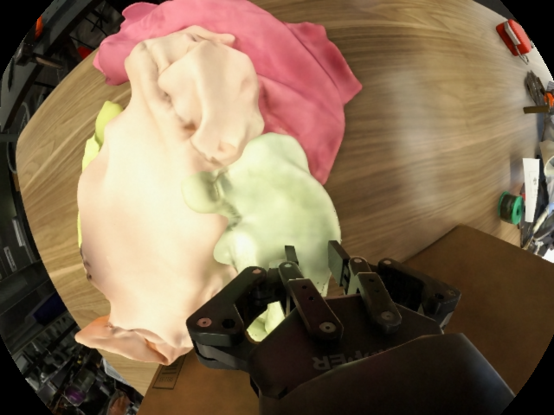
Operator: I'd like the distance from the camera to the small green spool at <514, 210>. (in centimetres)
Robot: 17.6cm
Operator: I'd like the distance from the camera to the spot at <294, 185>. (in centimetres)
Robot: 15.1cm
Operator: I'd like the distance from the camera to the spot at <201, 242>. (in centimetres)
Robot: 13.7cm
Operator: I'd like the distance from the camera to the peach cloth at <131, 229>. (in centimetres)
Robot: 12.7cm
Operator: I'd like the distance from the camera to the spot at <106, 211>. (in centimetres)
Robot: 11.9cm
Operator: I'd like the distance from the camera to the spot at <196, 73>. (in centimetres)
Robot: 8.4cm
